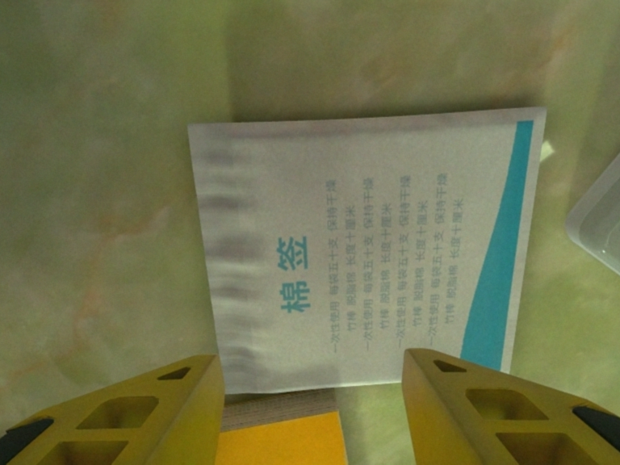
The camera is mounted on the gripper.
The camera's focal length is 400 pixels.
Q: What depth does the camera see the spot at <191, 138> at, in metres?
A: ~0.115 m.
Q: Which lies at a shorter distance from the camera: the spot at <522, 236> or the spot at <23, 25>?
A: The spot at <23, 25>.
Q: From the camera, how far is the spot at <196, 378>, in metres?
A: ~0.079 m.
